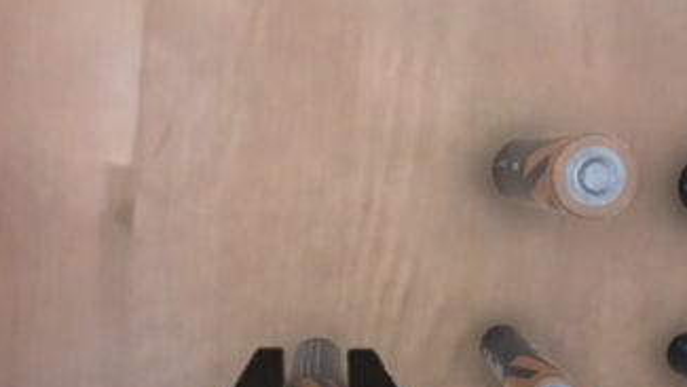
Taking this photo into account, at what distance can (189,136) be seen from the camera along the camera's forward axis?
18.1cm

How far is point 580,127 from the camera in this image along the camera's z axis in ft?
0.598

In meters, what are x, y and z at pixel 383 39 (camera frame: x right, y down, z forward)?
(0.009, -0.034, 0.181)

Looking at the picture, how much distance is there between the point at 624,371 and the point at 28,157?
5.55 inches

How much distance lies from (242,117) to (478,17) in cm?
5.6

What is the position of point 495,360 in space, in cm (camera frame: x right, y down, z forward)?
(3.1, 3.4, 16.7)

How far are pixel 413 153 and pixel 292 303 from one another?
0.043 meters

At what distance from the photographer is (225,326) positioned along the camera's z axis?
0.183m

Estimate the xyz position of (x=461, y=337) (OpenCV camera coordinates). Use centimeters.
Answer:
(2.7, 3.2, 18.4)

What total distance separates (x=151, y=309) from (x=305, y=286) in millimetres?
35

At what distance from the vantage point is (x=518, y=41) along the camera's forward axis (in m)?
0.181

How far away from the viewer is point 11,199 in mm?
181

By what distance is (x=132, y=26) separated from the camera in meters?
0.179

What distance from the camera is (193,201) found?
0.182m

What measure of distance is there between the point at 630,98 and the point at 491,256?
0.152ft

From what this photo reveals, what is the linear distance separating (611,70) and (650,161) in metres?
0.022

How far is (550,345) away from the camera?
18.5 cm

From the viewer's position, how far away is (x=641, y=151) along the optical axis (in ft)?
0.600
